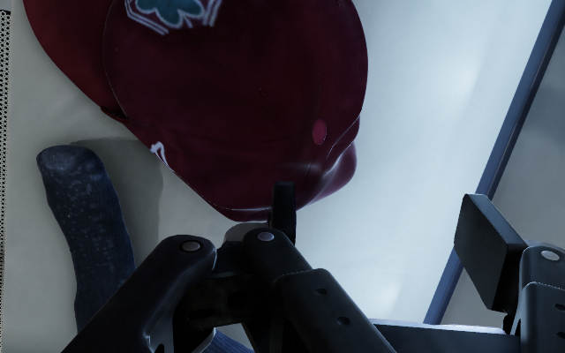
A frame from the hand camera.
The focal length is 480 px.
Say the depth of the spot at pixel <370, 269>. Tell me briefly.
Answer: Close to 17.7 inches.
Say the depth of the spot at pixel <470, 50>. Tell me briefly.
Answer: Close to 15.2 inches.
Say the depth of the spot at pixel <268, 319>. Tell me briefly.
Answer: Close to 4.9 inches.
